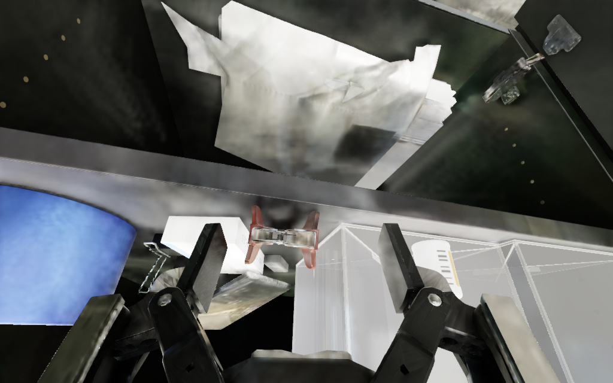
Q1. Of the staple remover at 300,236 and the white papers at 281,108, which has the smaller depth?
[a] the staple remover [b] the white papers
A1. [a]

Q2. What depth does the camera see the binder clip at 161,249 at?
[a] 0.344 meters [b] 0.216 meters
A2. [b]

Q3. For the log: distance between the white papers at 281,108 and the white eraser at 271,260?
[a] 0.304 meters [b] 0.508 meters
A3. [a]

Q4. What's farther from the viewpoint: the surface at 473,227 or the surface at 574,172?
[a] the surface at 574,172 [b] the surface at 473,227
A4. [a]

